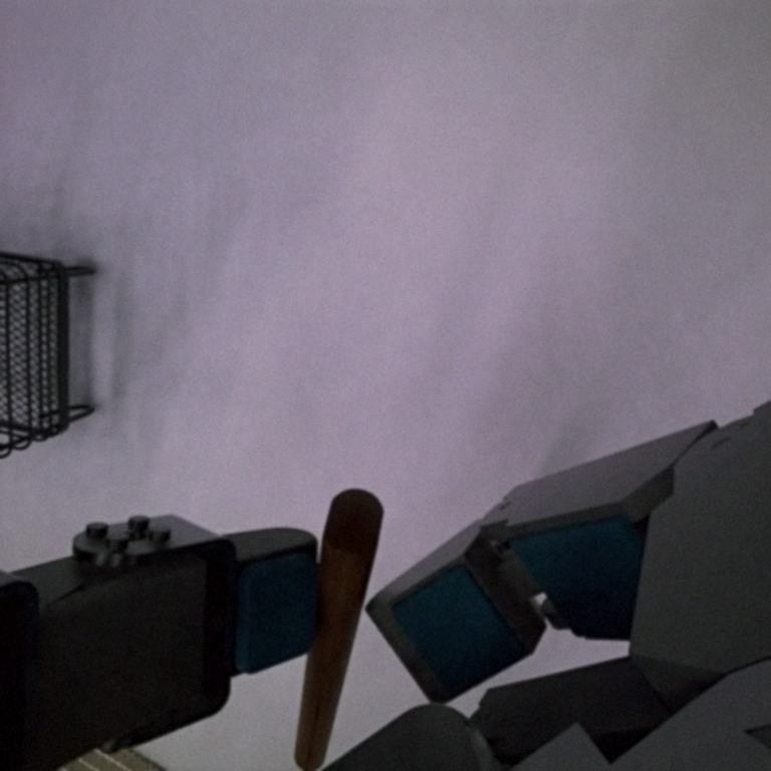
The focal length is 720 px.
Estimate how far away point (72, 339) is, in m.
0.34
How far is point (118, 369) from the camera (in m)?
0.34
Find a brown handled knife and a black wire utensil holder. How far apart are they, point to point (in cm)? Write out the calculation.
Brown handled knife: at (345, 560), depth ≈ 14.1 cm
Black wire utensil holder: at (61, 328), depth ≈ 30.9 cm
Gap in the image plane ≈ 14.3 cm
Depth gap = 30.9 − 14.1 = 16.8 cm
Straight-line distance = √(gap in the image plane² + depth gap²) = √(14.3² + 16.8²) = 22.1 cm
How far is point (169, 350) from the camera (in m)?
0.33
